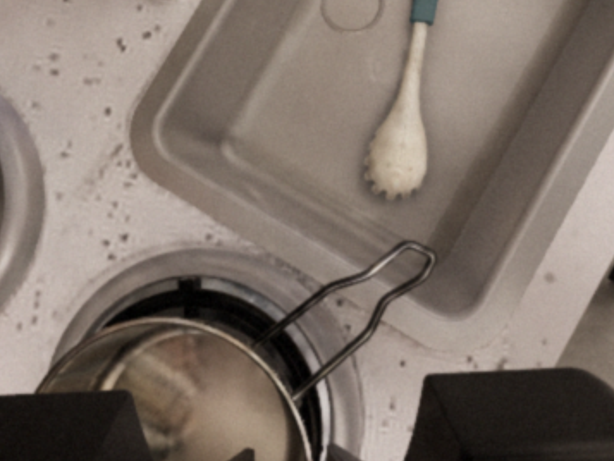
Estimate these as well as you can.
How far into the scene is the pasta server at (405,135), counting from the camera (inches)? Digits only.
Answer:
9
Please give distance of the pasta server at (405,135) from the spot at pixel (473,358). Report lengths in inches. Digits only.
Answer:
4
please estimate depth for the spot at pixel (527,233)
Report lengths in inches. Digits only.
Answer:
7
Tell me the distance between the camera and the spot at pixel (444,336). Report lengths in inches. Digits only.
Answer:
7
Depth to the spot at pixel (253,252), please. Report lengths in inches. Digits only.
Answer:
8
What is the distance between the camera and the spot at pixel (571,169) (inches)? Digits only.
Answer:
7
Camera-to-spot at pixel (215,436) range (inches)? Digits only.
Answer:
7
